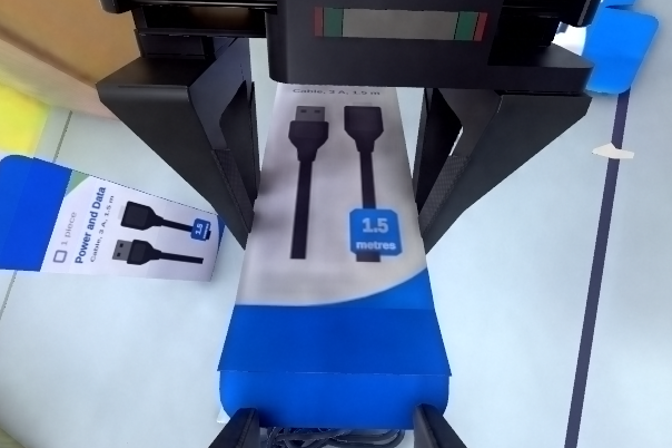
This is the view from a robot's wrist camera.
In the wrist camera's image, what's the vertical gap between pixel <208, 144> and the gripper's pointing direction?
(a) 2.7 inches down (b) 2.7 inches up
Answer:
(b) 2.7 inches up
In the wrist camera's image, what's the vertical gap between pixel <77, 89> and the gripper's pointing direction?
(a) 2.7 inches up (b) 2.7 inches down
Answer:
(a) 2.7 inches up
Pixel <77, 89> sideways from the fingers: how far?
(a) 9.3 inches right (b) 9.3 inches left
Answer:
(b) 9.3 inches left
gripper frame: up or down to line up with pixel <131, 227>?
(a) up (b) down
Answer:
(b) down
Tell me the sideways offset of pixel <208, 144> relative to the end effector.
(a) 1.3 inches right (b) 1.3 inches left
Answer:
(b) 1.3 inches left
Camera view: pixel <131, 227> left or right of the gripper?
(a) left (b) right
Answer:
(a) left
